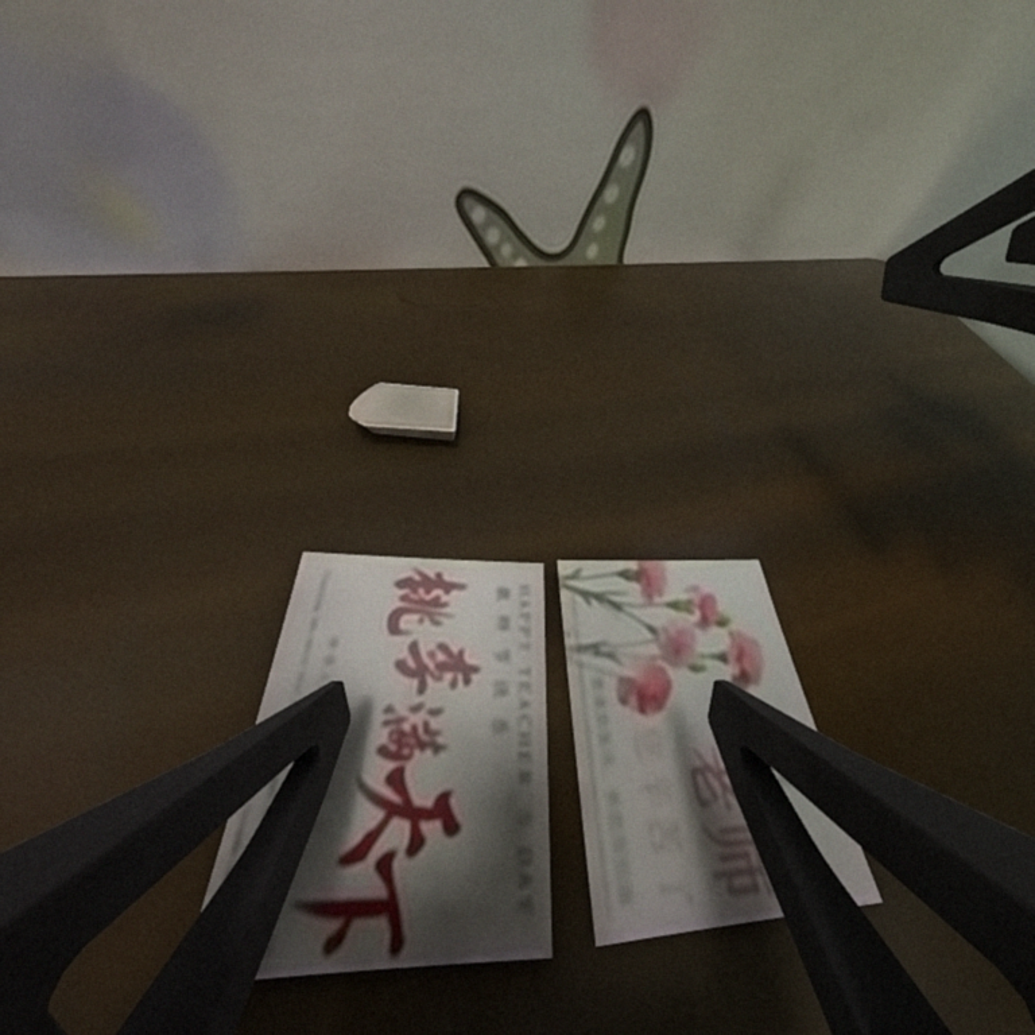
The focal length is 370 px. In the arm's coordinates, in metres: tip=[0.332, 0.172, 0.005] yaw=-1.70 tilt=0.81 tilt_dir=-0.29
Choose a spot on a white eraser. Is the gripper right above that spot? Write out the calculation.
White eraser: at (418, 406)
Spot straight below the gripper: (514, 699)
Gap right in the picture ≈ -0.044 m
Gap up in the picture ≈ 0.118 m
Picture right, in the arm's axes = (cos(yaw), sin(yaw)) = (cos(-1.70), sin(-1.70)) = (-0.129, -0.992)
Picture up, in the arm's axes = (-sin(yaw), cos(yaw)) = (0.992, -0.129)
Move = gap right × picture right + gap up × picture up = -0.044 × (-0.129, -0.992) + 0.118 × (0.992, -0.129) = (0.123, 0.028) m
Goal = tip + move = (0.332, 0.172) + (0.123, 0.028) = (0.455, 0.200) m
Distance to move = √(0.123² + 0.028²) = 0.126 m
Lined up (within 0.02 m)? 0.126 ≥ 0.02, so no
